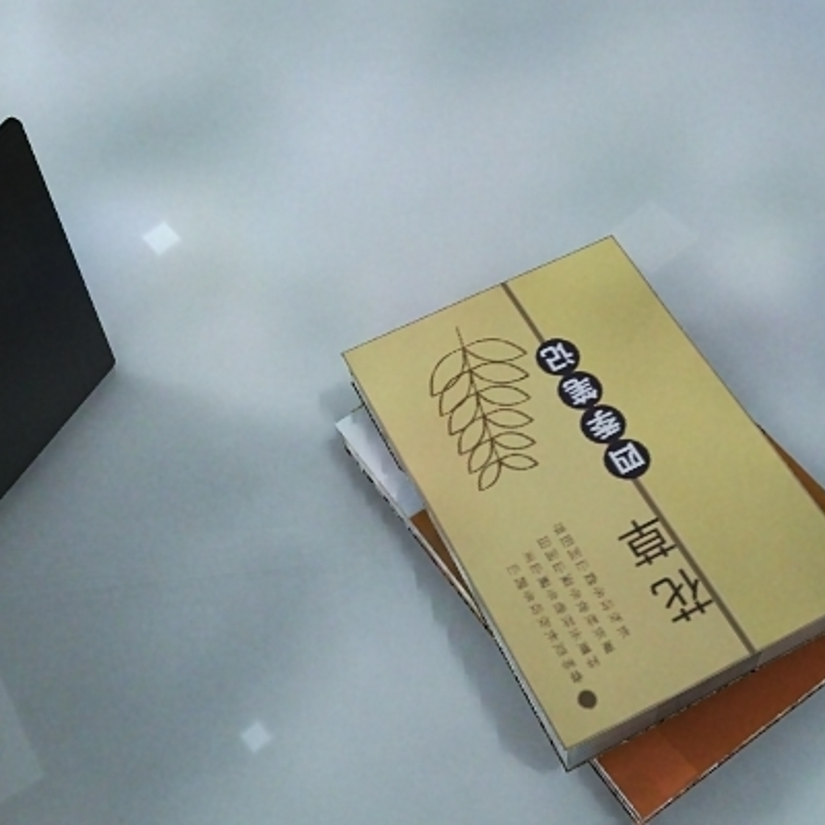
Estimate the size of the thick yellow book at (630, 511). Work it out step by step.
Real size ≈ 20.5 cm
Opposite edges: (504, 282), (727, 686)
Size in pixels = √((727 − 504)² + (686 − 282)²) = 461 px
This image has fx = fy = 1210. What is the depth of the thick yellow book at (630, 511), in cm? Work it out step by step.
Depth = focal length × real size ÷ size in pixels = 1210 × 20.5 ÷ 461 = 53.8 cm
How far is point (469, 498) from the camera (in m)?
0.505
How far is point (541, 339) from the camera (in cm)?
54.2
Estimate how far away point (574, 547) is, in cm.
49.0
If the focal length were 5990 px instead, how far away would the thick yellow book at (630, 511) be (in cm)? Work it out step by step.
Depth = focal length × real size ÷ size in pixels = 5990 × 20.5 ÷ 461 = 266.4 cm
